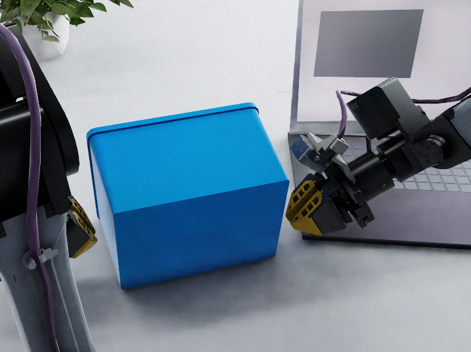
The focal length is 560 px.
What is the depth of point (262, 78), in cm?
118.5
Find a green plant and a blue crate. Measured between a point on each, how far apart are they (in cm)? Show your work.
Green plant: at (27, 2), depth ≈ 112.0 cm
Blue crate: at (162, 207), depth ≈ 66.3 cm
Gap in the image plane ≈ 43.8 cm
Depth gap = 112.0 - 66.3 = 45.7 cm
Total distance = √(gap in the image plane² + depth gap²) = √(43.8² + 45.7²) = 63.3 cm
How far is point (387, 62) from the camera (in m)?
0.93
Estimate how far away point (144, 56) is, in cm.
128.8
